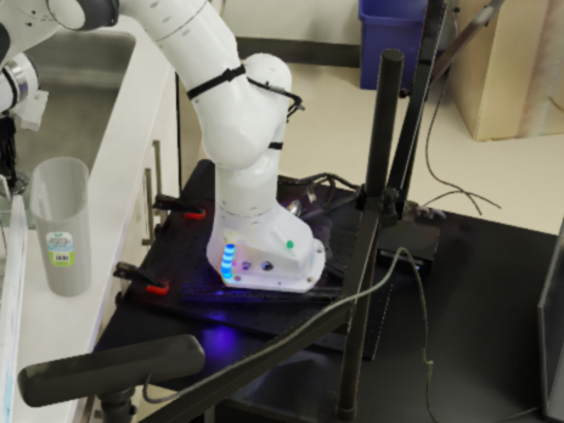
[INFO] the white wire dish rack at (x=6, y=370) depth (from camera) (cm): 148
[INFO] the surface at (x=492, y=216) vs the surface at (x=148, y=113) depth delta (cm): 105
[INFO] nearest to cam (the surface at (x=513, y=39)|the surface at (x=421, y=62)): surface at (x=421, y=62)
[INFO] the surface at (x=22, y=417) z distance from camera (cm): 156
[INFO] 3D distance between the white wire dish rack at (x=6, y=370) and the surface at (x=22, y=417) (cm): 12
